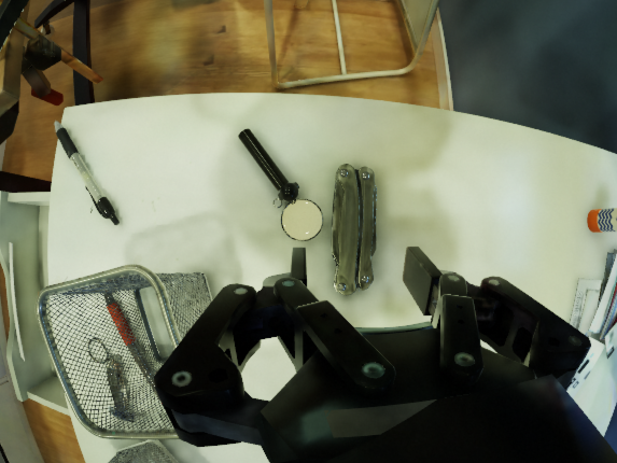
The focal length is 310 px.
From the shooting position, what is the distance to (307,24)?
0.981 metres

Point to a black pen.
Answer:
(106, 204)

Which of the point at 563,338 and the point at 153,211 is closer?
the point at 563,338

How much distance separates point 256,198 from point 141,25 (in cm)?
128.9

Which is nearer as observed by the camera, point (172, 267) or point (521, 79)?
point (172, 267)

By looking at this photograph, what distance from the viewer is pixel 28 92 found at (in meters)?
0.957

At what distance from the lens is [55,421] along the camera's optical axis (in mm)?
956

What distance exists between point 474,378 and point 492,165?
24.4 cm

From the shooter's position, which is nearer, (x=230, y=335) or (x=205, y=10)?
(x=230, y=335)

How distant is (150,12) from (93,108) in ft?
3.872

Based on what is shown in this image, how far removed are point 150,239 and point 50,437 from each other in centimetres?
176.1

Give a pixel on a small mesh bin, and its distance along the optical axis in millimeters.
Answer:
(157, 310), 240 millimeters

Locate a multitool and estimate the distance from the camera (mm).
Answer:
[356,222], 229 mm

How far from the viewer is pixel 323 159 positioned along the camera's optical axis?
0.806 ft

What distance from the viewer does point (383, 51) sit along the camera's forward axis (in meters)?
0.986

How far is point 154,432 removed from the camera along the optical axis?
0.135 m

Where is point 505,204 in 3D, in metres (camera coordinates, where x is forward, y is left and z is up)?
(0.248, -0.184, 0.024)

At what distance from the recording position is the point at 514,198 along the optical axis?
249 millimetres

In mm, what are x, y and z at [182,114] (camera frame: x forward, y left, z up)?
(244, 111, 101)

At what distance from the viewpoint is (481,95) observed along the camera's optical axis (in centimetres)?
72.2
